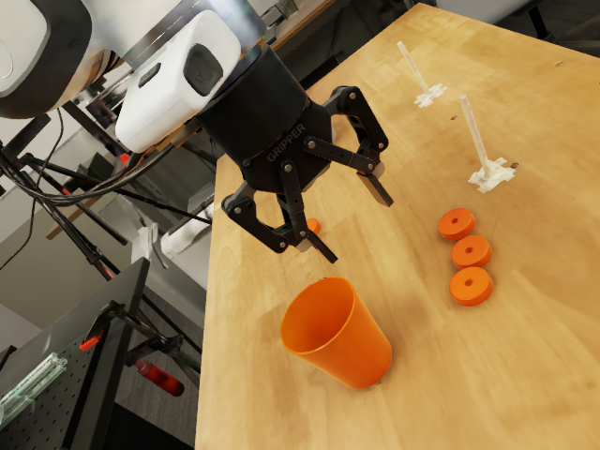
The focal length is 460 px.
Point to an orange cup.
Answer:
(345,329)

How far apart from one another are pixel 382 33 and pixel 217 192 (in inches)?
20.50

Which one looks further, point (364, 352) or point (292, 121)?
point (364, 352)

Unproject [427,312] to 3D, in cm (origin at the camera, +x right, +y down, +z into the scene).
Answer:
(11.9, 8.2, 42.9)

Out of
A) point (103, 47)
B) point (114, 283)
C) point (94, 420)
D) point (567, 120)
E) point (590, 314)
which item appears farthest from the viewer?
point (114, 283)

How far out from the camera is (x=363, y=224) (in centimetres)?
58.8

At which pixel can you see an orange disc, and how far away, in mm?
(462,226), 461 mm

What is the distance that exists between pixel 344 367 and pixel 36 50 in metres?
0.31

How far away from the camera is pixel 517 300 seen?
1.246 feet

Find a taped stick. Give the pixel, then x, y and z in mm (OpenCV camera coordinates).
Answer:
(492, 179), at (207, -49, 493)

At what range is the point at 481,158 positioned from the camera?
0.49m

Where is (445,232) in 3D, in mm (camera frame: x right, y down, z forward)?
(149, 8, 469)

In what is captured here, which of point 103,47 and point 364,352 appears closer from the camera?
point 103,47

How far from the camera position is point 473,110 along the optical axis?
23.97 inches

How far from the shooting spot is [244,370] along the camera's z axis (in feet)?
1.76

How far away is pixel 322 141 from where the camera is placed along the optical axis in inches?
13.78

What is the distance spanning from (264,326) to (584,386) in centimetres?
35.2

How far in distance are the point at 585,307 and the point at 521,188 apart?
155 millimetres

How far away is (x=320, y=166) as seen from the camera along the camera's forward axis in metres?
0.36

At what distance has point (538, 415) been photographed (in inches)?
12.26
